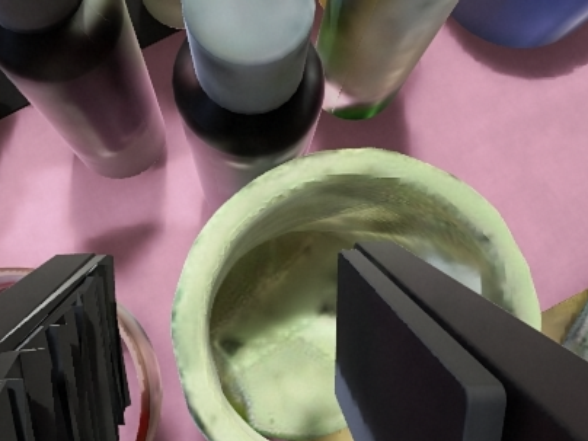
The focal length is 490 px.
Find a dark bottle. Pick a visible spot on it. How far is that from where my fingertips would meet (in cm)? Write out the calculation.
Where the fingertips would meet: at (229, 329), depth ≈ 8.4 cm
Dark bottle: at (53, 56), depth ≈ 9.9 cm
Ahead = object depth - fingertip depth = 9.9 - 8.4 = 1.5 cm
Right of the fingertips ≈ -3.6 cm
Down from the fingertips ≈ -5.4 cm
Distance = √(ahead² + right² + down²) = √(1.5² + (-3.6)² + (-5.4)²) = 6.7 cm
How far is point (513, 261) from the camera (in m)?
0.098
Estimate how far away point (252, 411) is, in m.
0.159
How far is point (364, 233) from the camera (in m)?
0.146
